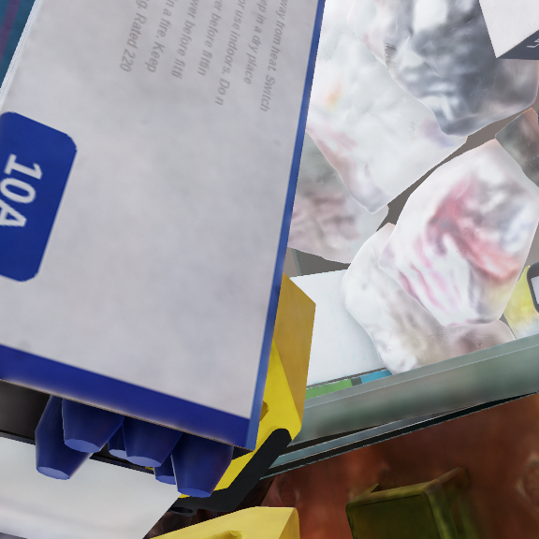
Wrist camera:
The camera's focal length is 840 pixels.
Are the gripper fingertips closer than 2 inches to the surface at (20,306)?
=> no
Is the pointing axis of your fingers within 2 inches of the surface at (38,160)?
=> no
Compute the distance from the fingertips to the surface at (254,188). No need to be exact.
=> approximately 4 inches
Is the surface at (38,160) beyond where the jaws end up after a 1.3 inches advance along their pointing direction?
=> yes
